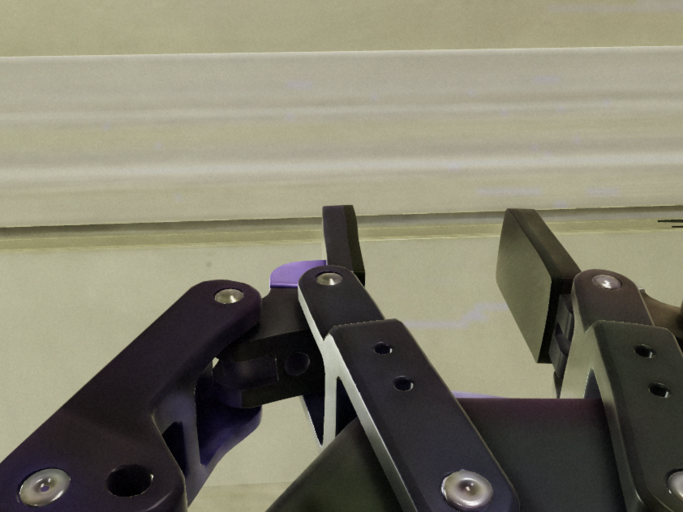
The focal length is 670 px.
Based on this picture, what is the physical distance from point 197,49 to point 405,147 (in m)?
0.09

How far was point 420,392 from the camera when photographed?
3.50 inches

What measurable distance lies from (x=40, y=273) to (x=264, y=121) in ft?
0.36

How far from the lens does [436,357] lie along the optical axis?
0.937ft

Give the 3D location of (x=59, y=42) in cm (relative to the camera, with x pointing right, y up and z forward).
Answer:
(-11.3, 8.5, 26.5)

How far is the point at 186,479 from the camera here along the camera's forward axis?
10.6 cm

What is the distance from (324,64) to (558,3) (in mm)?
105

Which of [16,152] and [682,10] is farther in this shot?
[682,10]

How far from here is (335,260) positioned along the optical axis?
138 millimetres

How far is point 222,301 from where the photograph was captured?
0.383 ft

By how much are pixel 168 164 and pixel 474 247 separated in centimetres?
13.0

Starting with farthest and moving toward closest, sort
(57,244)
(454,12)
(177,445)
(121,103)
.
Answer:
(57,244) → (454,12) → (121,103) → (177,445)

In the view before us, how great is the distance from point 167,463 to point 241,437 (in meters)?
0.04

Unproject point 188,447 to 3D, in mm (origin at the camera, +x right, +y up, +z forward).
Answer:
(-24, -30, 105)

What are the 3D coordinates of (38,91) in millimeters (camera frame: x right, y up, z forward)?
(-115, 62, 251)

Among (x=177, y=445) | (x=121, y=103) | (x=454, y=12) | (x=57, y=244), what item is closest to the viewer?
(x=177, y=445)

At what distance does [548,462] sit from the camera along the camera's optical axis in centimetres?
8.8

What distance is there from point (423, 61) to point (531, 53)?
0.04 meters

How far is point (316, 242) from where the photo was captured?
27.9 centimetres

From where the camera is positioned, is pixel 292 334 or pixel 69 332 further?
pixel 69 332

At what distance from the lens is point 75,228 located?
271 mm

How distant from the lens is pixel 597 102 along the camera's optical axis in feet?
0.89

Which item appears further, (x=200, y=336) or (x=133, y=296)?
(x=133, y=296)
